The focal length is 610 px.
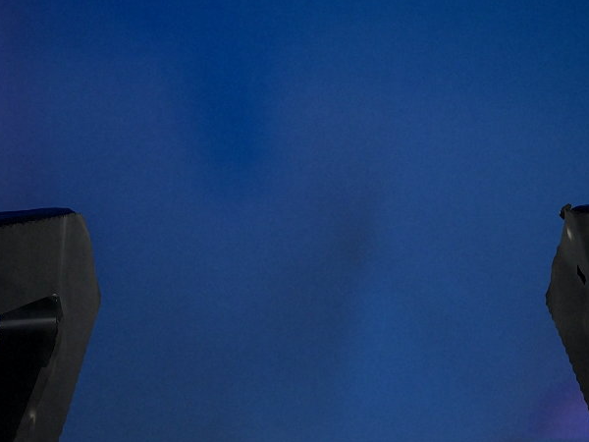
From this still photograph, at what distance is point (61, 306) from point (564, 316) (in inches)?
2.34

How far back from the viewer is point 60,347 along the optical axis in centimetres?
6.6

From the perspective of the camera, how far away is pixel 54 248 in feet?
0.21

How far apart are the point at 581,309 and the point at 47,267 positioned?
0.06 meters

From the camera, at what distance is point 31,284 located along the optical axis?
0.06 m

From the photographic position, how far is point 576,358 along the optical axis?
7.2cm

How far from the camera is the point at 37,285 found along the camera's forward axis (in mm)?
60

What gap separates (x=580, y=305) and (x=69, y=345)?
5.9 centimetres

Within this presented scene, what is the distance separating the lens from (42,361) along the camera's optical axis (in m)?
0.07

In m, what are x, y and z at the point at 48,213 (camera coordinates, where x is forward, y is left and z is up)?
(0.064, 0.026, 0.001)

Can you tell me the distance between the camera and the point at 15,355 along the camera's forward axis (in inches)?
2.56

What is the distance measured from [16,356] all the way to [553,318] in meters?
0.07

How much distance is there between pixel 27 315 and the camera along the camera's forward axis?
6.6cm

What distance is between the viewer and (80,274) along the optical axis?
7.3 cm

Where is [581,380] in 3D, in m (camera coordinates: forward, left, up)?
(0.071, -0.033, -0.019)

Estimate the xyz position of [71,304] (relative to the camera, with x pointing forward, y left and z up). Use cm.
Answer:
(6.9, 2.6, -1.0)
